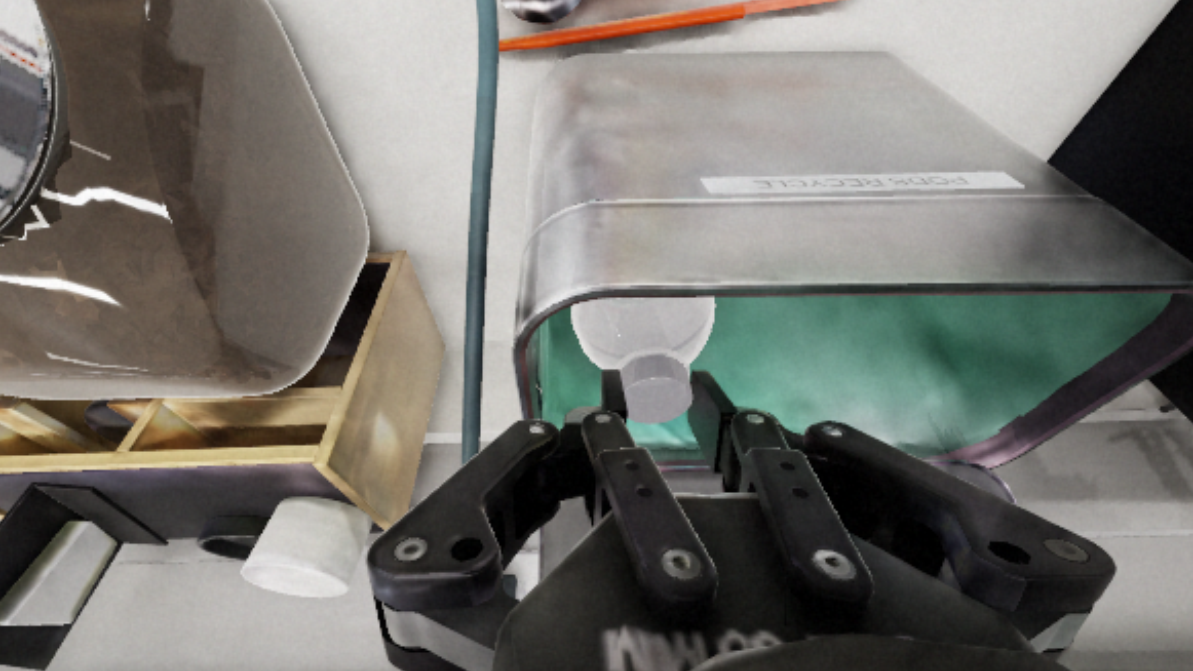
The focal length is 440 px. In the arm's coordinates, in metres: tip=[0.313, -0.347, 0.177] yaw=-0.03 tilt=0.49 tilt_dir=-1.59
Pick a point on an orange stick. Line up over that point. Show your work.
Orange stick: at (705, 17)
Going straight down, the gripper lands at: (619, 163)
Offset right in the picture ~ 0.042 m
Offset up in the picture ~ 0.073 m
Picture right, in the arm's axes = (cos(yaw), sin(yaw)) = (cos(-0.03), sin(-0.03)) = (1.000, -0.030)
Picture up, in the arm's axes = (-sin(yaw), cos(yaw)) = (0.030, 1.000)
Move = offset right * picture right + offset up * picture up = 0.042 * (1.000, -0.030) + 0.073 * (0.030, 1.000) = (0.044, 0.072) m
Goal = tip + move = (0.313, -0.347) + (0.044, 0.072) = (0.357, -0.275) m
Length of the move = sqrt(0.044**2 + 0.072**2) = 0.084 m
Lined up to begin with (within 0.02 m)? 0.084 >= 0.02, so no
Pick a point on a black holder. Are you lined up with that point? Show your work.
Black holder: at (54, 585)
Going straight down, the gripper lands at: (619, 163)
Offset right in the picture ~ -0.349 m
Offset up in the picture ~ -0.160 m
Picture right, in the arm's axes = (cos(yaw), sin(yaw)) = (cos(-0.03), sin(-0.03)) = (1.000, -0.030)
Picture up, in the arm's axes = (-sin(yaw), cos(yaw)) = (0.030, 1.000)
Move = offset right * picture right + offset up * picture up = -0.349 * (1.000, -0.030) + (-0.160) * (0.030, 1.000) = (-0.354, -0.150) m
Goal = tip + move = (0.313, -0.347) + (-0.354, -0.150) = (-0.041, -0.497) m
Length of the move = sqrt((-0.354)**2 + (-0.150)**2) = 0.384 m
Lined up (within 0.02 m)? 0.384 >= 0.02, so no
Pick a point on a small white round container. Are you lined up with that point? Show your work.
Small white round container: at (309, 536)
Going straight down, the gripper lands at: (619, 163)
Offset right in the picture ~ -0.190 m
Offset up in the picture ~ -0.135 m
Picture right, in the arm's axes = (cos(yaw), sin(yaw)) = (cos(-0.03), sin(-0.03)) = (1.000, -0.030)
Picture up, in the arm's axes = (-sin(yaw), cos(yaw)) = (0.030, 1.000)
Move = offset right * picture right + offset up * picture up = -0.190 * (1.000, -0.030) + (-0.135) * (0.030, 1.000) = (-0.194, -0.129) m
Goal = tip + move = (0.313, -0.347) + (-0.194, -0.129) = (0.119, -0.476) m
Length of the move = sqrt((-0.194)**2 + (-0.129)**2) = 0.233 m
Lined up (within 0.02 m)? 0.233 >= 0.02, so no
